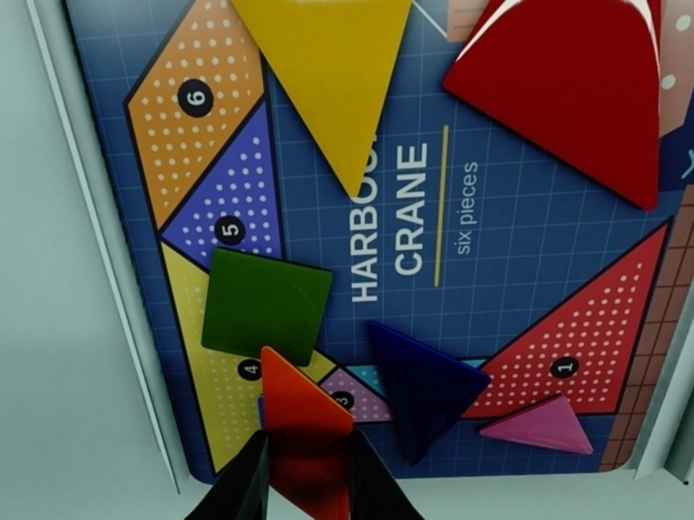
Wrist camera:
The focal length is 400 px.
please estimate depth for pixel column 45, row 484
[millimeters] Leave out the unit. 158
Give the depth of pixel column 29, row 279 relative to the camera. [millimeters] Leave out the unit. 126
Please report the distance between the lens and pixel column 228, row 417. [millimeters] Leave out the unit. 124
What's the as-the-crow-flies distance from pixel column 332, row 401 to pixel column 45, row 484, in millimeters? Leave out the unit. 149
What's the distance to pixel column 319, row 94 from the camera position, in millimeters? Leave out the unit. 85
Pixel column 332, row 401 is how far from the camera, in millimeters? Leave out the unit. 94
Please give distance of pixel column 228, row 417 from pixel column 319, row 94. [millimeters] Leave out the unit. 99
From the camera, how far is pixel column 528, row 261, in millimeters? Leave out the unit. 107
